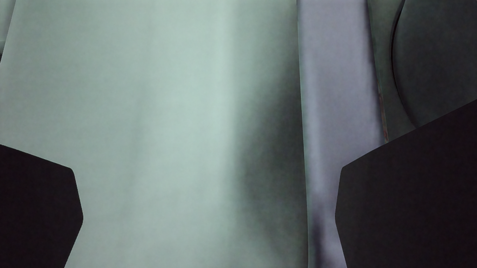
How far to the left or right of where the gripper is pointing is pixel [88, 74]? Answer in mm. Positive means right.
-57
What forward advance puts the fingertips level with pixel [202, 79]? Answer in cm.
10.9
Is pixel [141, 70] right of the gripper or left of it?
left
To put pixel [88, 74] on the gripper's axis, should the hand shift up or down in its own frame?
down
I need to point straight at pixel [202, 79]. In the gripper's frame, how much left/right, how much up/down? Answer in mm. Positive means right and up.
(-9, -28)
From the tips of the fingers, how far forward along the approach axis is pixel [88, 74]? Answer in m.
0.116
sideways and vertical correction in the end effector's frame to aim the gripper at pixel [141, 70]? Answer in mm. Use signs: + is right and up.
(-35, -27)
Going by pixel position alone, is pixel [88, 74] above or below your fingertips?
Above.
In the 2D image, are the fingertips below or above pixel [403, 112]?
Below.
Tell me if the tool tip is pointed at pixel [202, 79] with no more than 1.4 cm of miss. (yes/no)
No.
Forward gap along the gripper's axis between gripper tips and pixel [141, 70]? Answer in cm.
11.5
